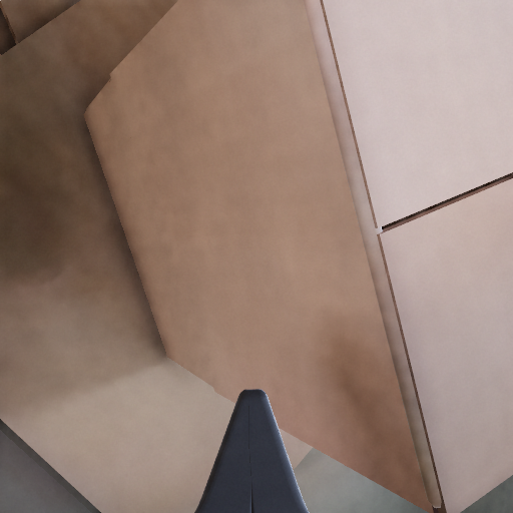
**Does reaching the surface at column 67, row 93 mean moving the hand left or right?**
Left

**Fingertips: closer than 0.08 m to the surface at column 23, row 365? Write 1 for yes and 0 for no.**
0

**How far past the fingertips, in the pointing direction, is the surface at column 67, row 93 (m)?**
0.186 m

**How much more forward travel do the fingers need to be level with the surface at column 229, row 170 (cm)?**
6.4 cm

